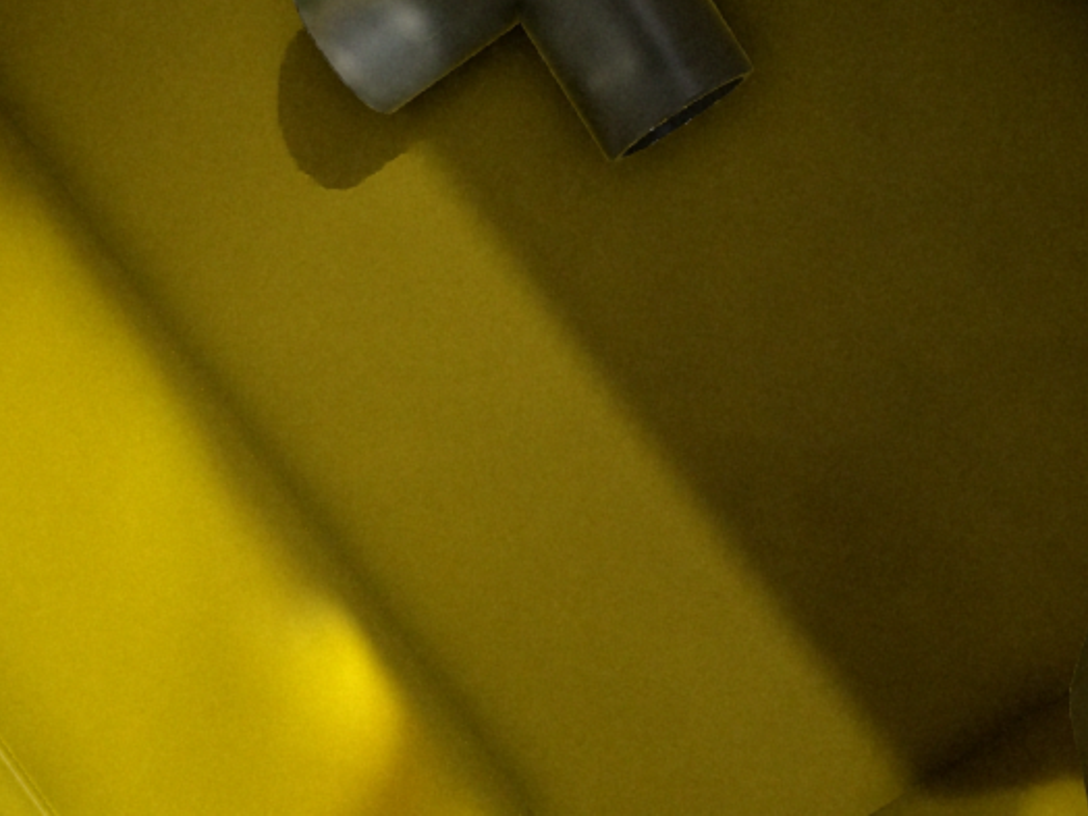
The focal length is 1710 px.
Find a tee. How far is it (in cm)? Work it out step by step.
Position in the image: (628, 17)
Endpoints: (311, 40), (736, 40)
Span in pixels = 736 − 311 = 425 px
True span ≈ 5.2 cm
Distance from the camera = focal length × true span ÷ span in pixels = 1710 × 5.2 ÷ 425 = 20.9 cm
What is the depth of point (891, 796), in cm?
22.8
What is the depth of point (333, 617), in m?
0.231
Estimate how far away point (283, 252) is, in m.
0.240
